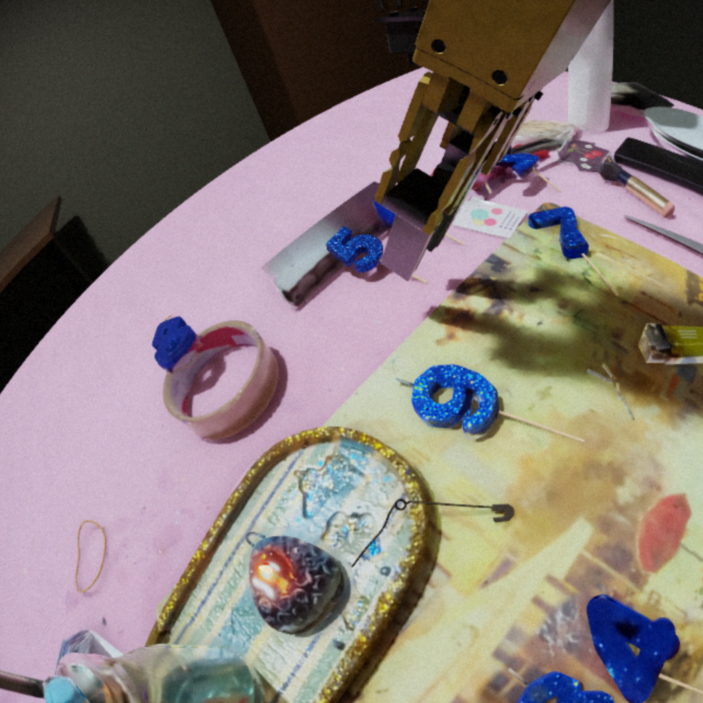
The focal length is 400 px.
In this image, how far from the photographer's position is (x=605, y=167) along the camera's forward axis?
33.6 centimetres

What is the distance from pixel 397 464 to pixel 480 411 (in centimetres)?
5.7

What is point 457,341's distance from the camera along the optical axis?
0.263 meters

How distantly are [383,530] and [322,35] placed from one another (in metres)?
1.837

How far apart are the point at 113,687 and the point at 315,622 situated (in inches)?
4.11

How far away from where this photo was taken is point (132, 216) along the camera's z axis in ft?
5.752

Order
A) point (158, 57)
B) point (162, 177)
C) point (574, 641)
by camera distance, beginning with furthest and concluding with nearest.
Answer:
point (162, 177)
point (158, 57)
point (574, 641)

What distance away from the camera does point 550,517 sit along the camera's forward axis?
6.97 inches

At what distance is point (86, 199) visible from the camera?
1.552 metres

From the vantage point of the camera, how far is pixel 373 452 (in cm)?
21.7

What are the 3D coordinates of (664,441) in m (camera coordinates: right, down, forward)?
(0.182, 0.047, 0.178)

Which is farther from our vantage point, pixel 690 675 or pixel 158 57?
pixel 158 57

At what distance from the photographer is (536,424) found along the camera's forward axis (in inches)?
8.16

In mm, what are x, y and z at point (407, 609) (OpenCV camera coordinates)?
(26, 129, 170)

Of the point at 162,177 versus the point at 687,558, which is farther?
the point at 162,177

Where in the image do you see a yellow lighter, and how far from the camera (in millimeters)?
(670, 338), 207 millimeters

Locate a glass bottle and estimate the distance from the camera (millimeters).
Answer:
(217, 702), 128 millimeters

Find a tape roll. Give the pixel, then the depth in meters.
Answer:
[257,389], 0.265 meters

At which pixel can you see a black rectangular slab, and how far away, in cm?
(672, 169), 31.6 cm

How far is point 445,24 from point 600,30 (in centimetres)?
43.6

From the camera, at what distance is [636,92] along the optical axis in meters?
0.433
